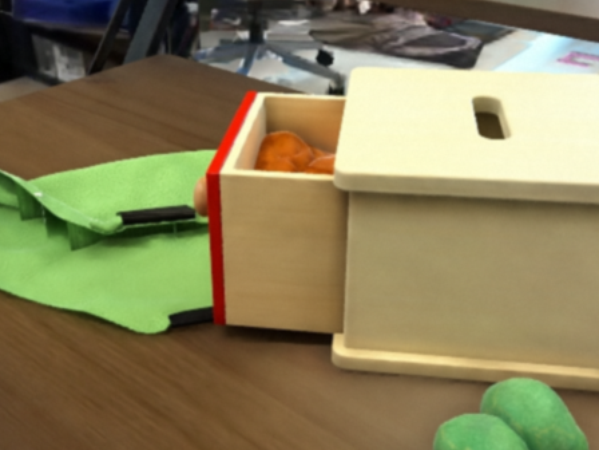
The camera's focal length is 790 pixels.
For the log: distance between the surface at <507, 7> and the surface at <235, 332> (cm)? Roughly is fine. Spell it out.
twenty-nine centimetres
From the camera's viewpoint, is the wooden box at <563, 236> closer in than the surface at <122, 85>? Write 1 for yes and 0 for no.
1
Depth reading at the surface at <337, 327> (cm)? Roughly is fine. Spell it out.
forty-one centimetres
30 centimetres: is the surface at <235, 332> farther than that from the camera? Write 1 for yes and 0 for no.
1
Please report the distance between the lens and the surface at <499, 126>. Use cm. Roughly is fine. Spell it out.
forty-six centimetres
